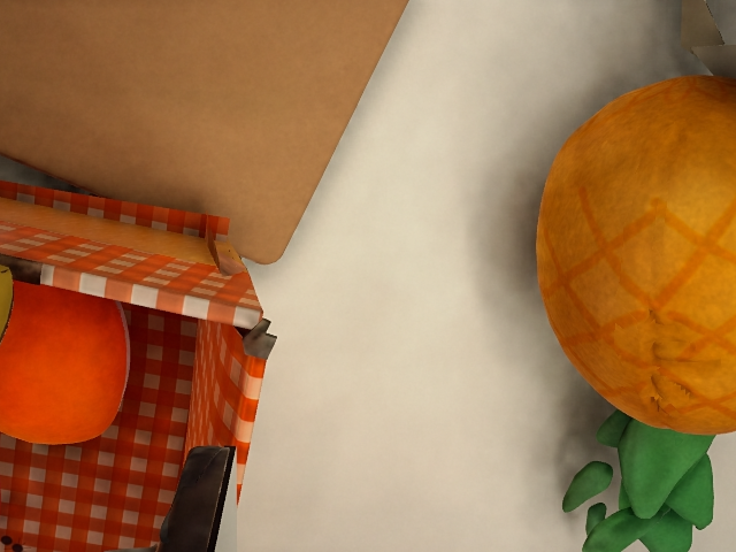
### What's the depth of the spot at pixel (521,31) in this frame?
30.8 cm

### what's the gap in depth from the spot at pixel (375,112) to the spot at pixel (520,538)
7.1 cm

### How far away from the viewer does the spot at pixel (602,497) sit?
38.0 cm

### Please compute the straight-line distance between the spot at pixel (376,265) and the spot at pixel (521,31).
8.6 cm

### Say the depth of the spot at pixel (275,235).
30.7 cm

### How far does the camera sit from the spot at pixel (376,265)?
33.3 cm

